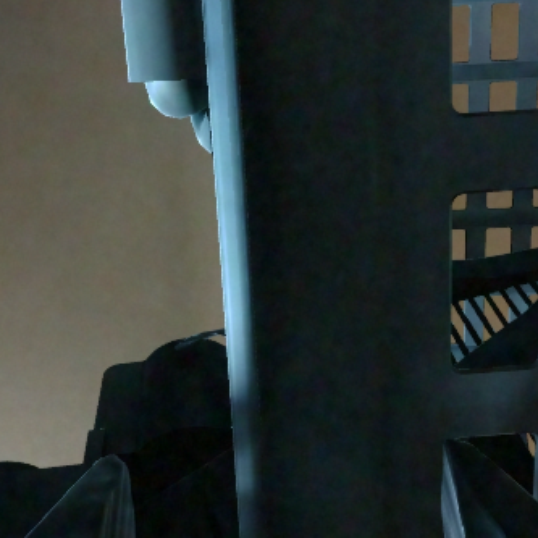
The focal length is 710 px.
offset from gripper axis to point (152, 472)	Left by 4.5 centimeters, then down by 14.3 centimeters.
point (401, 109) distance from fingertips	5.3 centimeters.
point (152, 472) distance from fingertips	21.4 centimeters.
